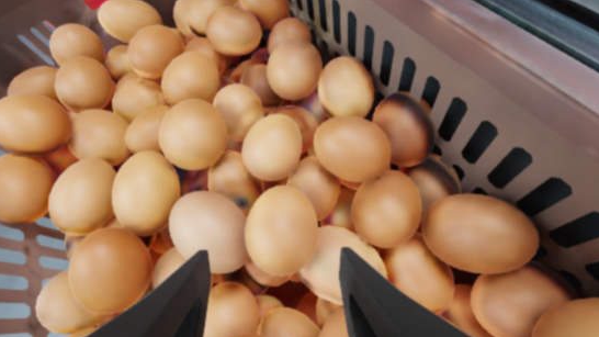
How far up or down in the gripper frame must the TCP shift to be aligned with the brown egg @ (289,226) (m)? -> 0.016 m down
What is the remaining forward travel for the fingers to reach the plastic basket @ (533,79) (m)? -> Around 0.031 m
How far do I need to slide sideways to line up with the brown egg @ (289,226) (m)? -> 0.007 m right
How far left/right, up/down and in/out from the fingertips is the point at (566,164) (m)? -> 0.118 m right, then 0.026 m up, then 0.025 m forward
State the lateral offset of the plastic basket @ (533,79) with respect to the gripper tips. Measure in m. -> 0.099 m right
